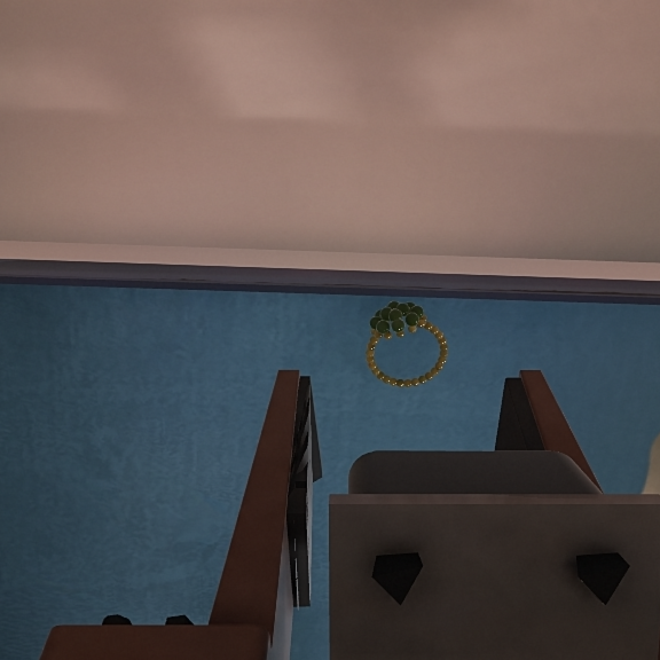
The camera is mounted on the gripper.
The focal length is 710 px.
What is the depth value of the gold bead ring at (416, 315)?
approximately 6.9 inches
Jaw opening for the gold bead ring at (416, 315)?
approximately 0.8 inches
